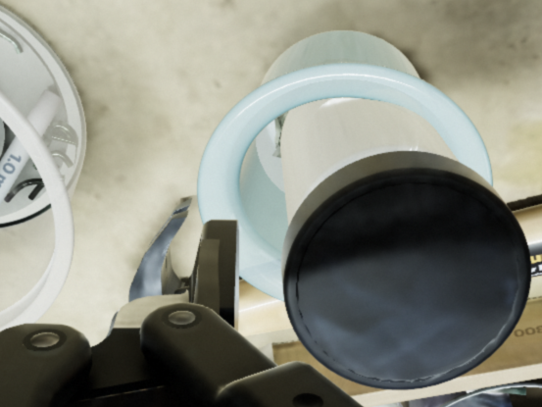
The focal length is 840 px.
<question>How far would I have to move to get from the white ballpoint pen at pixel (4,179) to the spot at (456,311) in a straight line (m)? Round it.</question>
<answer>Around 0.17 m</answer>
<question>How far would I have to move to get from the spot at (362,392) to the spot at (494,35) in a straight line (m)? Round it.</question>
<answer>Around 0.13 m</answer>
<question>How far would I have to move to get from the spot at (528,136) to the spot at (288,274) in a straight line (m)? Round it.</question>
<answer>Around 0.15 m</answer>
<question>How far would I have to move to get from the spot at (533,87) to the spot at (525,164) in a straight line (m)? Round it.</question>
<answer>Around 0.03 m</answer>
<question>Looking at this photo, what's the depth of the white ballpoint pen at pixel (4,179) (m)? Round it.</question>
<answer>Around 0.28 m</answer>
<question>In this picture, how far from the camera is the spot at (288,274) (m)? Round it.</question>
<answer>Around 0.17 m</answer>
